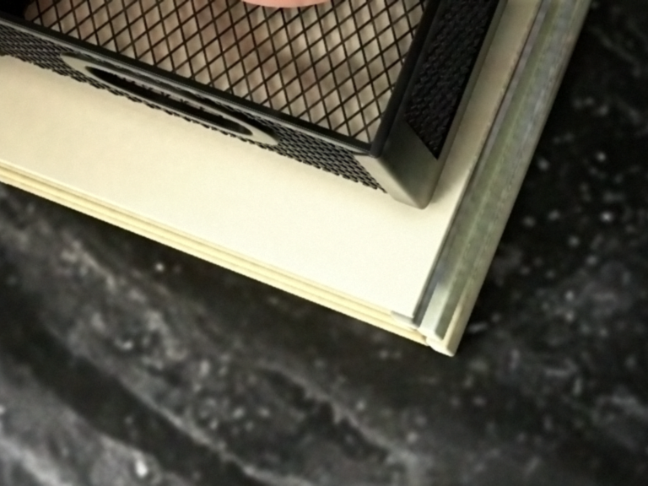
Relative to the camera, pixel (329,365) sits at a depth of 71.5 cm.
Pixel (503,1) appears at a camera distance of 65.5 cm.
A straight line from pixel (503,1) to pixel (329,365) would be 10.1 cm long.
